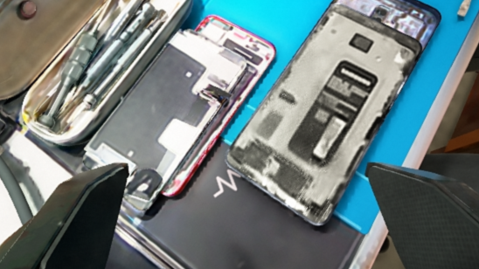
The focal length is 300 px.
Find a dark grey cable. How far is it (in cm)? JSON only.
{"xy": [11, 179], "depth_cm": 19.4}
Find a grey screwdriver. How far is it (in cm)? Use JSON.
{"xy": [67, 80], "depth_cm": 21.6}
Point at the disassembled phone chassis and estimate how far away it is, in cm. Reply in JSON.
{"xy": [364, 84], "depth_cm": 21.4}
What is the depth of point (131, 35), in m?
0.235
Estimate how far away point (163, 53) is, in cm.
22.8
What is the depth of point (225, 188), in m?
0.209
